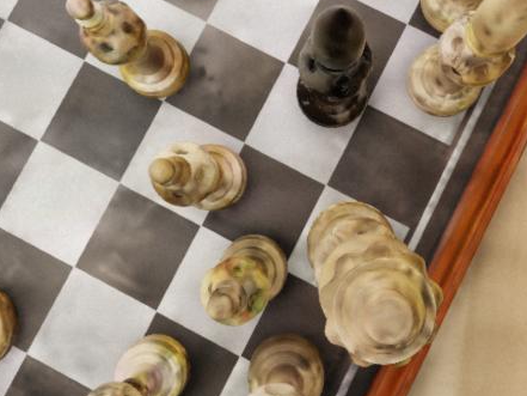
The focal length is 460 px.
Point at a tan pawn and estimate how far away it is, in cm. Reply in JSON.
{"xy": [172, 166], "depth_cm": 13.1}
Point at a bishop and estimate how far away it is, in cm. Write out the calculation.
Position in the image: (480, 62)
Edges: (453, 22), (503, 72)
Apparent size = √((503 − 453)² + (72 − 22)²) = 71 px
Real size ≈ 2.3 cm
Depth = focal length × real size / apparent size = 460 × 2.3 / 71 = 14.9 cm
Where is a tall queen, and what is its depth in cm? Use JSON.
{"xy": [371, 323], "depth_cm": 8.6}
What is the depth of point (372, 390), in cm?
18.8
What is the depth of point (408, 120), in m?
0.197
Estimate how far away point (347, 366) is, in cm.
18.9
